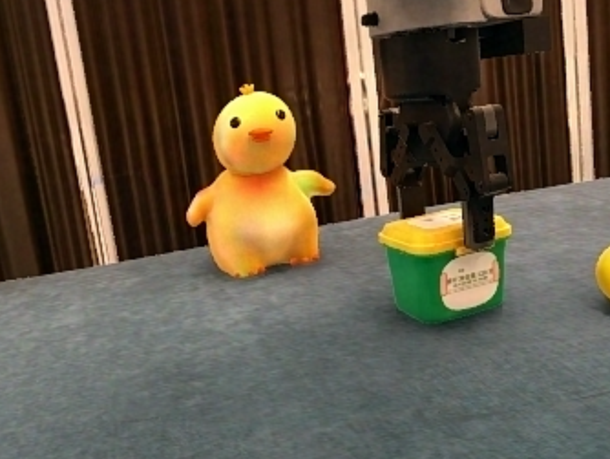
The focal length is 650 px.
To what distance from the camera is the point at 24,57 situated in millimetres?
1134

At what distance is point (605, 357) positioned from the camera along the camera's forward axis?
0.426m

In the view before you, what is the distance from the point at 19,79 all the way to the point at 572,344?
1.026 metres

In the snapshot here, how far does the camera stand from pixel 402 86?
476mm

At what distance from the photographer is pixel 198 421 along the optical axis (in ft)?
1.335

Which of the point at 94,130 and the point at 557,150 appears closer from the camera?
the point at 94,130

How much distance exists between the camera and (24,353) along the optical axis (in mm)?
557

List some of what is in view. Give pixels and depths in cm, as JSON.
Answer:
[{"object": "green lidded container", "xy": [477, 273], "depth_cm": 51.0}, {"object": "yellow toy", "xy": [245, 203], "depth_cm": 69.8}]

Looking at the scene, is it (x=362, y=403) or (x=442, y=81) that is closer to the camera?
(x=362, y=403)

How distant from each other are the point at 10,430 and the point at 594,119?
1.231m

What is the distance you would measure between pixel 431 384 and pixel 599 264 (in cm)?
17.9

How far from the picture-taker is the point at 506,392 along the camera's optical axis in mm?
397

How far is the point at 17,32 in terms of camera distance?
3.681ft

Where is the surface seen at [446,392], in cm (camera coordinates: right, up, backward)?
(8.7, -9.9, -40.6)

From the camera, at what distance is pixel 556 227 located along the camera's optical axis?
0.750m

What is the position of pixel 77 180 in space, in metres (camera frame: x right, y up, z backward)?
(-0.425, 0.093, -1.213)

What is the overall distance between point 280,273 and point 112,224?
2.151 feet

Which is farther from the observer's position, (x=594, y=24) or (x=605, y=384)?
(x=594, y=24)
